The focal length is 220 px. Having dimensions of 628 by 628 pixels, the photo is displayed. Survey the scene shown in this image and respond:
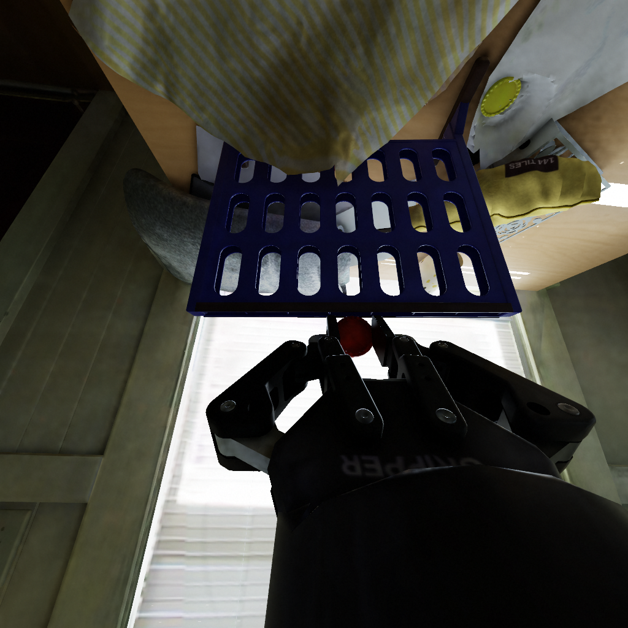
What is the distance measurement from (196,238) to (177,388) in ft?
1.147

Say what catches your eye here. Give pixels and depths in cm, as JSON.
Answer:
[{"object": "yellow pouch", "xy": [555, 180], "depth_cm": 23.1}, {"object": "white napkin", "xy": [559, 35], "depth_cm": 17.9}, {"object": "yellow disc", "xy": [493, 96], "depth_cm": 22.4}]

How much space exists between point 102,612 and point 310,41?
84.0cm

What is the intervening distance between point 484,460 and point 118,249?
0.861 meters

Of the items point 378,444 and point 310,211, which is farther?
point 310,211

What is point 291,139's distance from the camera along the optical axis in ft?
0.640

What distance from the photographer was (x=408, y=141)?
234 mm

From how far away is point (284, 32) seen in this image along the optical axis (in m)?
0.168

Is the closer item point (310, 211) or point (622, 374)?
point (310, 211)

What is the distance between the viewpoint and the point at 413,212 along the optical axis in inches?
12.44

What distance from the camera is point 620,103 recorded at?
0.230 meters

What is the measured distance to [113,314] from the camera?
1.838 ft

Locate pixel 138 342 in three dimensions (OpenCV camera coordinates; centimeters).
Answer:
(-44.1, 7.2, 54.2)

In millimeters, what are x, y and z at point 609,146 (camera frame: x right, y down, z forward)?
(367, -208, 268)

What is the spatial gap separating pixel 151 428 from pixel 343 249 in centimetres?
55.6

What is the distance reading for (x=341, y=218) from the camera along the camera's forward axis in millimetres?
390

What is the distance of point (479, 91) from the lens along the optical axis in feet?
0.739

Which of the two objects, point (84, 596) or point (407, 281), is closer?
point (407, 281)
